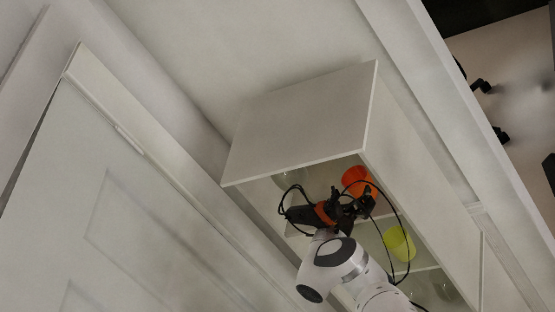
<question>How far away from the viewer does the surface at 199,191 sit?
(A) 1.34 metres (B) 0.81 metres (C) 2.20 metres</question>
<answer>C</answer>
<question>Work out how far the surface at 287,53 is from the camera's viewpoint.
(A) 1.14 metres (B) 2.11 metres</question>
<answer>B</answer>
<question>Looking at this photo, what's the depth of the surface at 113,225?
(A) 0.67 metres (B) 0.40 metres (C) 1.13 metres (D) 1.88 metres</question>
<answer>D</answer>
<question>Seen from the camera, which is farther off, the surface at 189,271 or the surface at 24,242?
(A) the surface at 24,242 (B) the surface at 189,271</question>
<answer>B</answer>
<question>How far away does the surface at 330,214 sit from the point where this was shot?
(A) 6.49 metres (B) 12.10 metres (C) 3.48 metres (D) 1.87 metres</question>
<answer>D</answer>
